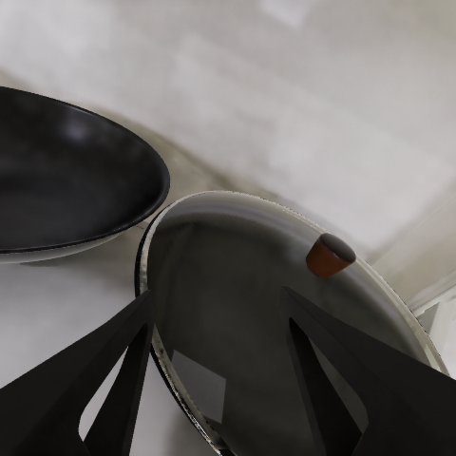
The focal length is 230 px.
Query: Ignoring left-right and up-down, how far ahead of the fingers along the gripper's axis is the black wok at (22,203)?
Result: 19.9 centimeters
Query: Which way should you move, and how far in each direction, so you point directly at pixel (11,173)?
Result: left by 29.0 centimeters, up by 0.6 centimeters
Query: Robot, is pixel (27,258) under 8 centimeters from your finger tips? (Y/N)
Result: N
Query: Please estimate how far pixel (11,173) lies ahead of the gripper tips along its pointing axis.
Result: 24.9 centimeters
